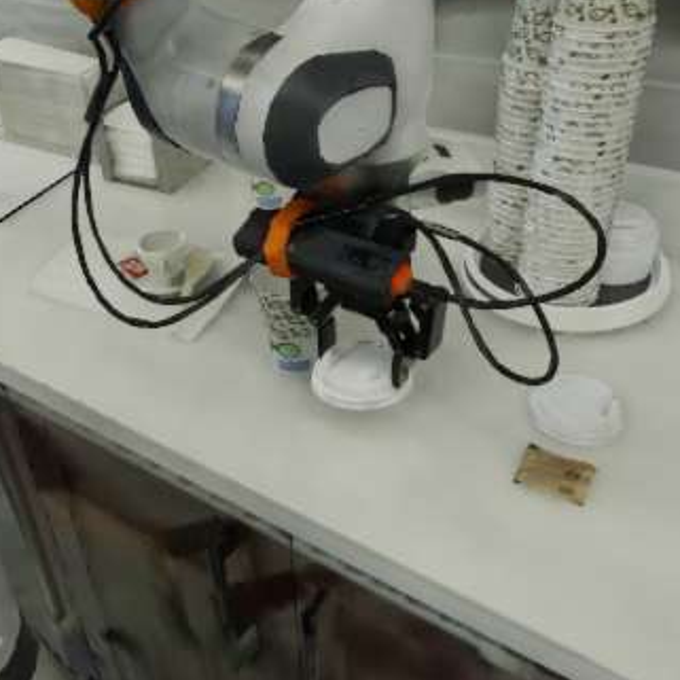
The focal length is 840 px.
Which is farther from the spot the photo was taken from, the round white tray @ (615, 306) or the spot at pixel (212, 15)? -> round white tray @ (615, 306)
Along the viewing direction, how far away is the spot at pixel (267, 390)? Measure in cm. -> 91.1
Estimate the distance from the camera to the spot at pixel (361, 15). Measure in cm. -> 54.1
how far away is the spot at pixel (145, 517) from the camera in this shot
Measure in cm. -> 102.2
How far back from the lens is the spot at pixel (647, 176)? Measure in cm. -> 106.9
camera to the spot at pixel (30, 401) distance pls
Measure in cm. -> 101.1
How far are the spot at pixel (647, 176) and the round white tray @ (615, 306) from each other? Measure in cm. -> 19.8
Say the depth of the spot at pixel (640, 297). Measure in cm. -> 98.0
